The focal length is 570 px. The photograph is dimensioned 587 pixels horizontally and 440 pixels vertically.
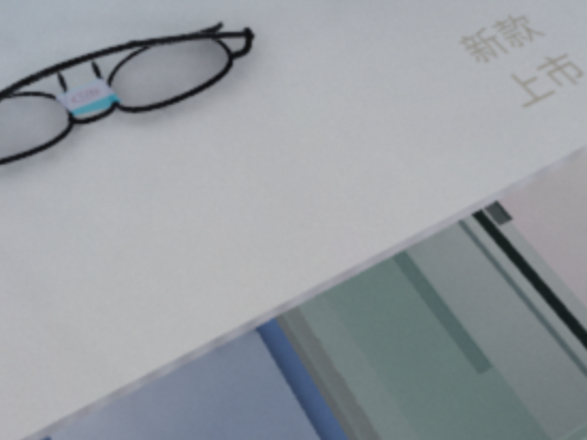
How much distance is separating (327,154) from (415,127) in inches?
1.39

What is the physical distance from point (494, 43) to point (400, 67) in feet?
0.13

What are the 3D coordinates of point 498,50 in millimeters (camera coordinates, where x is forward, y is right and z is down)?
(248, 78, -68)

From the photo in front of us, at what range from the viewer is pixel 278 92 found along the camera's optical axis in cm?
22.5

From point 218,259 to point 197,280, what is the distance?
0.034 feet

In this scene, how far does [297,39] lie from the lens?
0.24 meters

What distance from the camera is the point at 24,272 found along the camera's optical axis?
7.05 inches

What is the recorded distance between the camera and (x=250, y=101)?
222 mm

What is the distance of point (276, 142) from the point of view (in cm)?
21.5

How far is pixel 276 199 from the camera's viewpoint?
0.20 meters

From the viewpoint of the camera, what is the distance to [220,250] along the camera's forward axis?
19.3cm

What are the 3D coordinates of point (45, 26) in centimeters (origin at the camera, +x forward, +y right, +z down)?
(22.5, -10.5, -8.2)

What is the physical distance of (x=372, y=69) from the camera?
0.775ft

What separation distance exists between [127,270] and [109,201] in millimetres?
27

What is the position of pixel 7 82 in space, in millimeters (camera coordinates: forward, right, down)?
(211, -115, -55)

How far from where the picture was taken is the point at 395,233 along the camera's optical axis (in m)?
0.21
